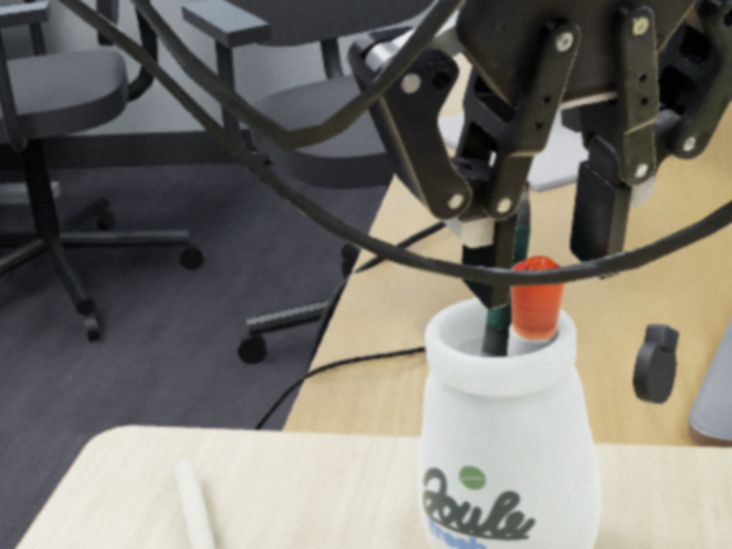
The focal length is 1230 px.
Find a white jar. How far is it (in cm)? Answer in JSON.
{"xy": [501, 528], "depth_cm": 44.0}
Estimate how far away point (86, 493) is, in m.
0.564
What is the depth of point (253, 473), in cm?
56.2
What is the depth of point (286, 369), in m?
2.324
